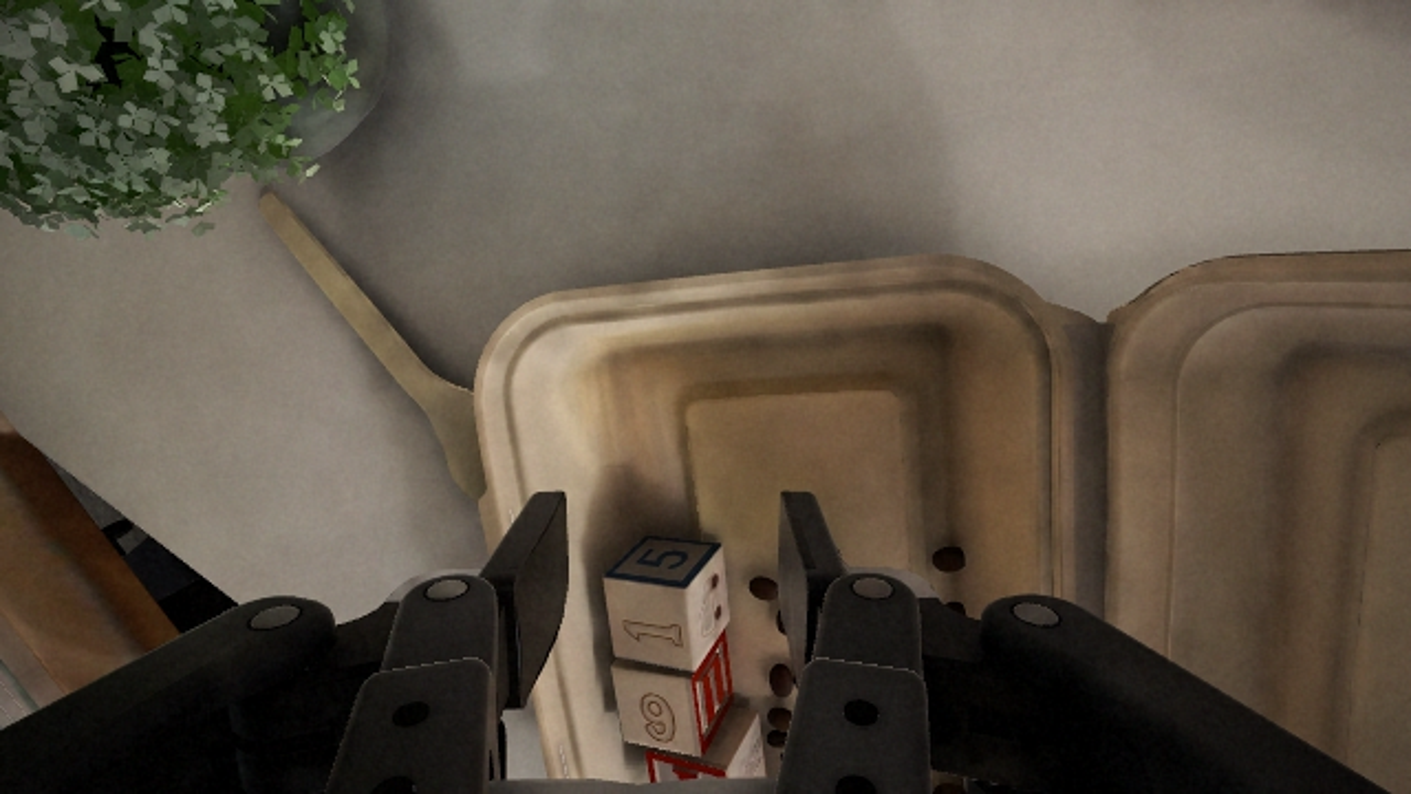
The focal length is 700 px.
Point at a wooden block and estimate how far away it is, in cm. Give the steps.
Pixel: (680, 609)
Opposite edges: (658, 666), (672, 538)
Apparent span = √((672 - 658)² + (666 - 538)²) = 129 px
Real span ≈ 4.1 cm
Depth = focal length · real span / apparent span = 700 · 4.1 / 129 = 22.2 cm
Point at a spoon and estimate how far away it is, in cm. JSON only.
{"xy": [417, 382], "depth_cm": 24.7}
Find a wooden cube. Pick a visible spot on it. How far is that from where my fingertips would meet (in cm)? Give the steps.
Where the fingertips would meet: pixel (674, 535), depth ≈ 13.8 cm
Wooden cube: pixel (671, 704), depth ≈ 22.4 cm
Forward = object depth - fingertip depth = 22.4 - 13.8 = 8.6 cm
Right of the fingertips ≈ -0.5 cm
Down from the fingertips ≈ 7.1 cm
Distance = √(forward² + right² + down²) = √(8.6² + (-0.5)² + 7.1²) = 11.2 cm
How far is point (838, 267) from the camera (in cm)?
16.6
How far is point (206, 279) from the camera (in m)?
0.272
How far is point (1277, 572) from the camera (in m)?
0.162
